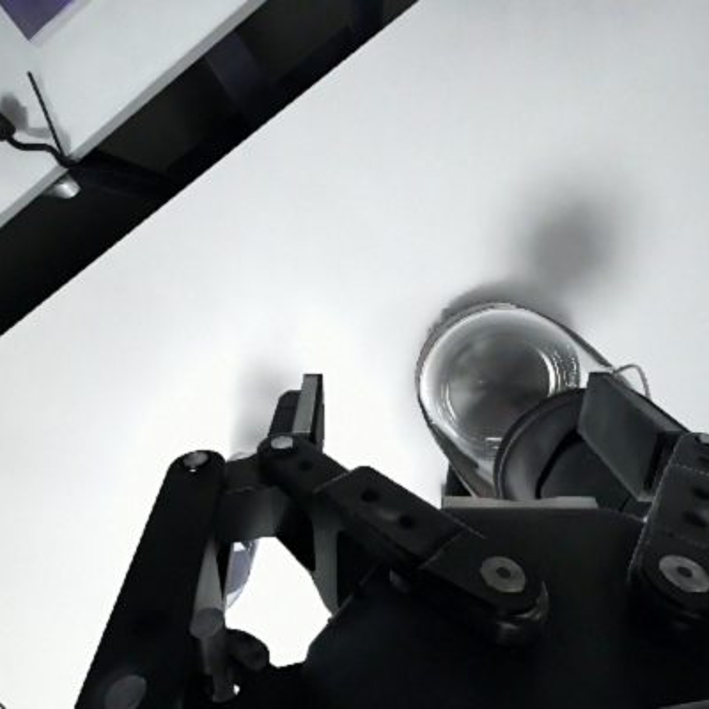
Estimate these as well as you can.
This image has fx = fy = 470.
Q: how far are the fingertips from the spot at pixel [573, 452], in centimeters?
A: 16.0 cm
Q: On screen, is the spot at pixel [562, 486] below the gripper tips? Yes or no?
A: yes
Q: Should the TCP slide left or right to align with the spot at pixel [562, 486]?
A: right
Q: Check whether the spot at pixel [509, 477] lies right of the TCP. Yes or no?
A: yes
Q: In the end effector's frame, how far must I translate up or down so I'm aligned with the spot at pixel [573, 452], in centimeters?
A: 8.8 cm down
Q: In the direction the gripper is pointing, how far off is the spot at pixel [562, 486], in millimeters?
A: 84 mm
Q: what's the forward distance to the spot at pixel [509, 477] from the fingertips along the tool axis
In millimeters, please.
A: 92 mm
